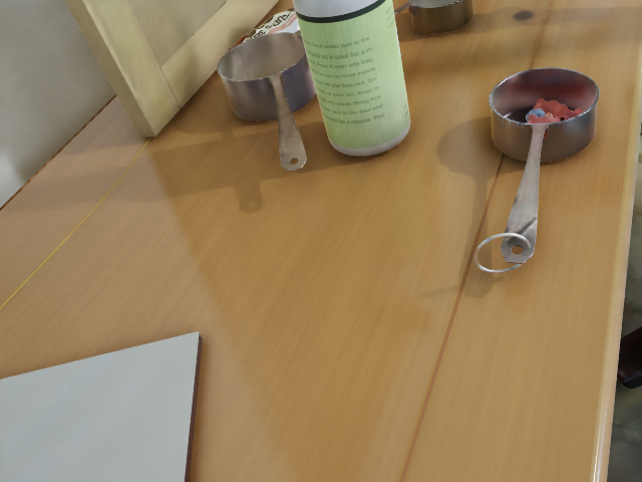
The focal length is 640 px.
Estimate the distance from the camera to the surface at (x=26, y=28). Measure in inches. Depth: 24.0 inches.
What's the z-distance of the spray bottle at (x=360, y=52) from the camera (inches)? Approximately 16.8 inches.
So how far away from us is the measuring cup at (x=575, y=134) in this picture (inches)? Looks like 16.6 inches.
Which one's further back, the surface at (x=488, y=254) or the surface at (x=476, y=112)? The surface at (x=476, y=112), I'd say.
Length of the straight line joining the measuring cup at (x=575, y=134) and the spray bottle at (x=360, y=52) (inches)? Roughly 6.0 inches in a straight line.
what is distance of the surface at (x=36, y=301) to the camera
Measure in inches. It's roughly 17.8 inches from the lens.
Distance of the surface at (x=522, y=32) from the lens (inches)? I'd say 22.5 inches.
